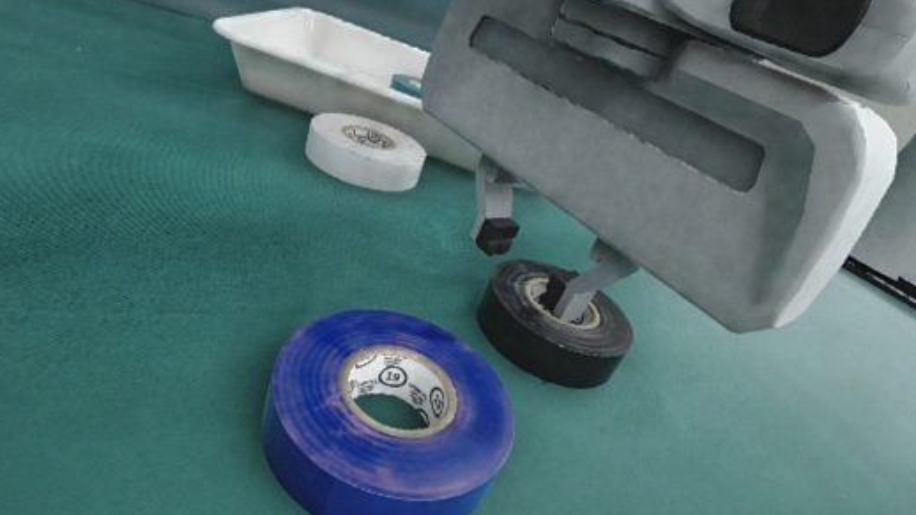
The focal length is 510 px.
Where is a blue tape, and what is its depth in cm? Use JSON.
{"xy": [359, 471], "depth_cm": 12.7}
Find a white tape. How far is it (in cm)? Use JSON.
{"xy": [398, 163], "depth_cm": 31.2}
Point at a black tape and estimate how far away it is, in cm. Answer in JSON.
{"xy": [508, 314], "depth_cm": 21.3}
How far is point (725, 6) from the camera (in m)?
0.141
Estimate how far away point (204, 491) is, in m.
0.131
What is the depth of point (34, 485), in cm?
11.9
